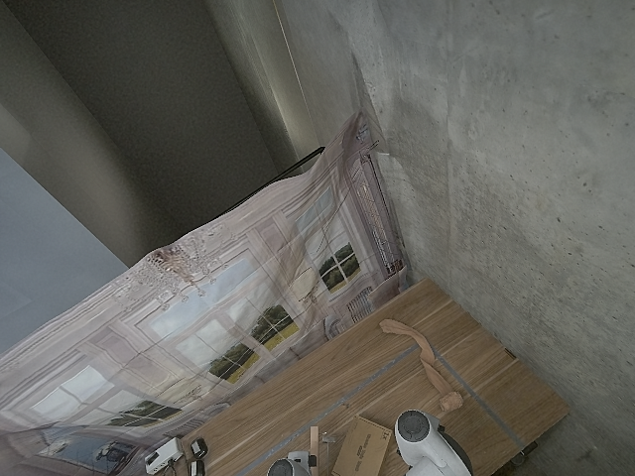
Are the camera and the tan arm wrap at <449, 396> less than 3 m apart? Answer in JSON. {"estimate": true}
Camera-to-wooden bar at <314, 440> range (meters)? Answer in JSON. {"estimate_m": 1.24}
What is the distance between the camera and the cardboard box at <356, 453> (meters)? Answer in JSON. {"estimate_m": 1.23}
